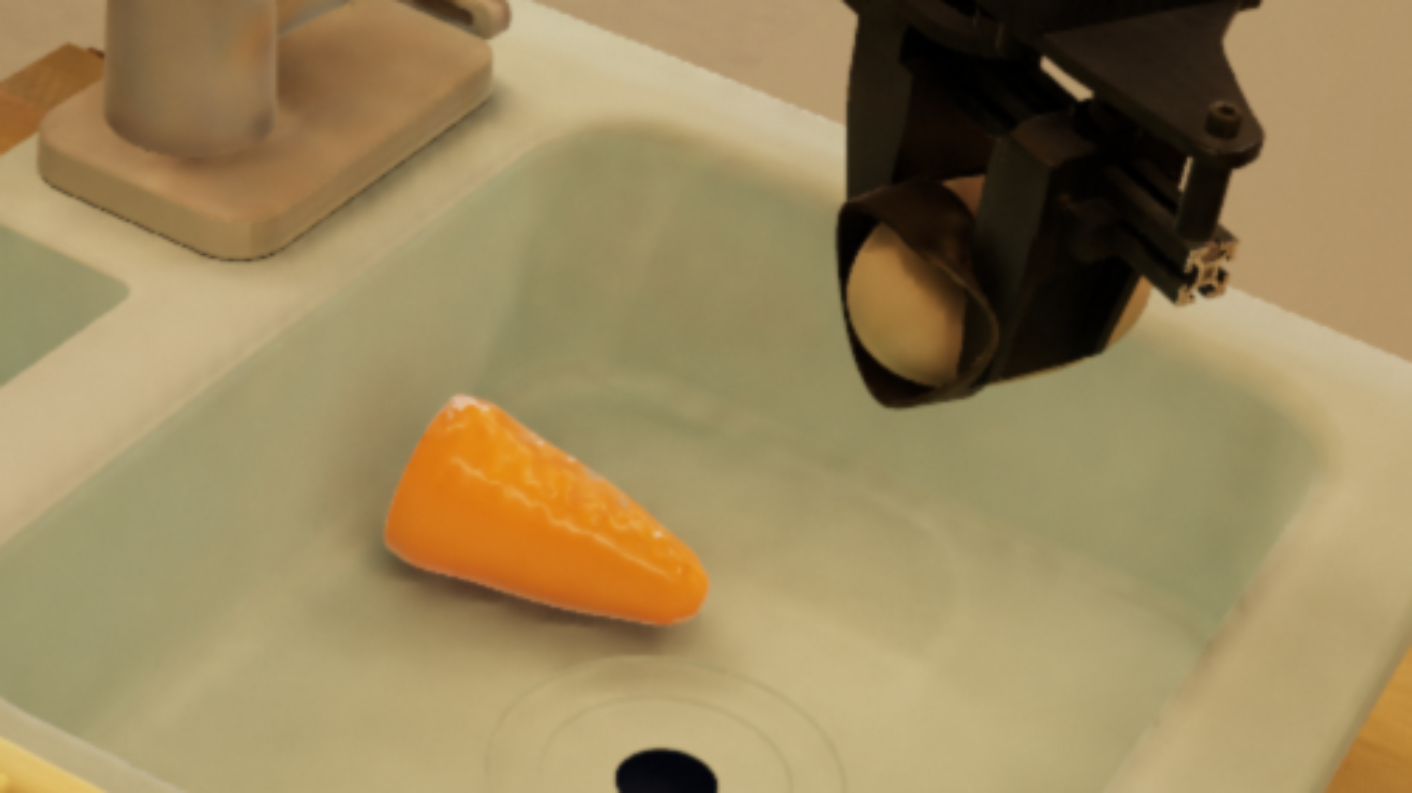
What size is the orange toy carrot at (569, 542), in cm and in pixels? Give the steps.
Real size ≈ 5.9 cm
Edge pixels: (407, 461), (699, 607)
Size in the image = sqrt((699 - 407)^2 + (607 - 461)^2) = 326 px
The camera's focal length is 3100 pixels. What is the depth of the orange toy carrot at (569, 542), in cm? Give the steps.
Distance from the camera = focal length * real size / size in the image = 3100 * 5.9 / 326 = 56.1 cm
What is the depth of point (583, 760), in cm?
54.9
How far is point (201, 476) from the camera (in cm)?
52.7
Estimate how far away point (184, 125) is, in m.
0.551
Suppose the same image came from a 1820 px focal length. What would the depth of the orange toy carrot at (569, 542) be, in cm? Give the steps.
Distance from the camera = focal length * real size / size in the image = 1820 * 5.9 / 326 = 32.9 cm
